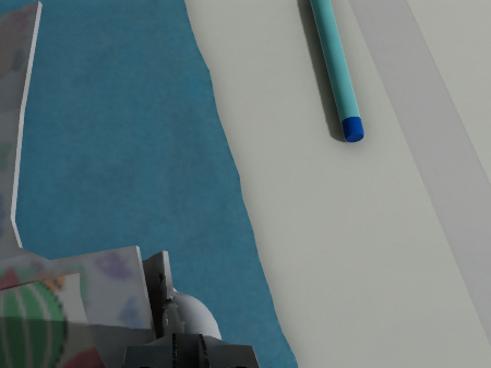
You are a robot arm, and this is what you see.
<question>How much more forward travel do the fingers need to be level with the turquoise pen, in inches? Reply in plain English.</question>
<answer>It's 8.0 inches.</answer>
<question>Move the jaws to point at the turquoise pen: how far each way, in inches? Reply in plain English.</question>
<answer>About 3.2 inches right and 4.7 inches up.</answer>
